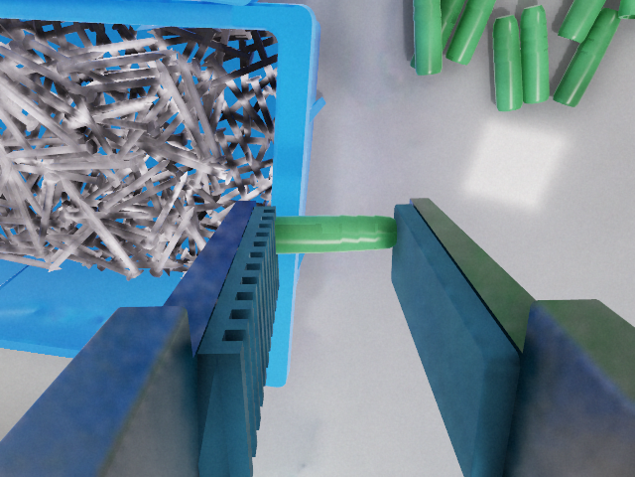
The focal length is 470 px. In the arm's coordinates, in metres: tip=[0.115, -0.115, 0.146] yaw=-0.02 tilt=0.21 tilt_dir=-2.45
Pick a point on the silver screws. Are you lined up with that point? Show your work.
Silver screws: pixel (239, 34)
Where the gripper would land: (356, 142)
Error right in the picture ≈ -0.032 m
Error up in the picture ≈ 0.031 m
Picture right, in the arm's axes = (cos(yaw), sin(yaw)) = (cos(-0.02), sin(-0.02)) = (1.000, -0.020)
Picture up, in the arm's axes = (-sin(yaw), cos(yaw)) = (0.020, 1.000)
Move = error right × picture right + error up × picture up = -0.032 × (1.000, -0.020) + 0.031 × (0.020, 1.000) = (-0.031, 0.032) m
Goal = tip + move = (0.115, -0.115) + (-0.031, 0.032) = (0.084, -0.083) m
Distance to move = √((-0.031)² + 0.032²) = 0.045 m
Lined up (within 0.02 m)? 0.045 ≥ 0.02, so no
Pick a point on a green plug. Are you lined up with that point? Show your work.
Green plug: pixel (425, 20)
Where the gripper would land: (356, 142)
Error right in the picture ≈ 0.017 m
Error up in the picture ≈ 0.034 m
Picture right, in the arm's axes = (cos(yaw), sin(yaw)) = (cos(-0.02), sin(-0.02)) = (1.000, -0.020)
Picture up, in the arm's axes = (-sin(yaw), cos(yaw)) = (0.020, 1.000)
Move = error right × picture right + error up × picture up = 0.017 × (1.000, -0.020) + 0.034 × (0.020, 1.000) = (0.018, 0.034) m
Goal = tip + move = (0.115, -0.115) + (0.018, 0.034) = (0.133, -0.081) m
Distance to move = √(0.018² + 0.034²) = 0.038 m
Lined up (within 0.02 m)? 0.038 ≥ 0.02, so no
